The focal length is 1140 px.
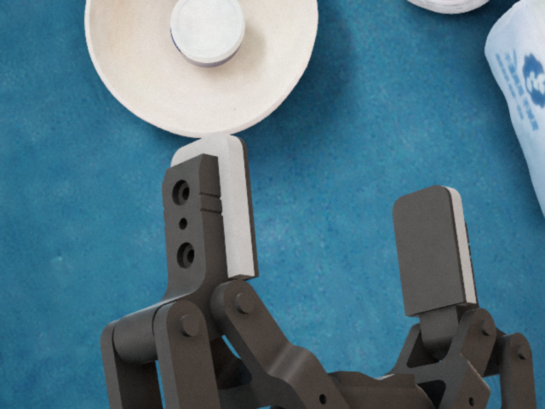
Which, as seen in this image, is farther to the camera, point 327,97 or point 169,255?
point 327,97

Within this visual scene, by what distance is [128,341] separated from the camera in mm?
261

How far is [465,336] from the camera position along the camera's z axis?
1.090 feet

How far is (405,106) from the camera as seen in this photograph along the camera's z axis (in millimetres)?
624

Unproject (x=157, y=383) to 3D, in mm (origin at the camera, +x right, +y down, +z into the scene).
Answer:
(-27, 42, 271)

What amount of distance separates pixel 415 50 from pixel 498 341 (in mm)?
302

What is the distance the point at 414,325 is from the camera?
354 millimetres

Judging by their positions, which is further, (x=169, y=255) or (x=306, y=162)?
(x=306, y=162)

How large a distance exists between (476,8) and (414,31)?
0.119ft

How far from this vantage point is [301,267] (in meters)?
0.618

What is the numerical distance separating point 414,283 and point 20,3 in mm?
368

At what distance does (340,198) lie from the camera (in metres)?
0.621

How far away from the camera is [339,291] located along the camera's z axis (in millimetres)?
616

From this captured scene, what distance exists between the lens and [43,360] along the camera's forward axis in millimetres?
619

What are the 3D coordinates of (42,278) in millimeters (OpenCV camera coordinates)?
(-126, 40, 624)

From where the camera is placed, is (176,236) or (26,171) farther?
(26,171)

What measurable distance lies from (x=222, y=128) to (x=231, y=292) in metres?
0.327
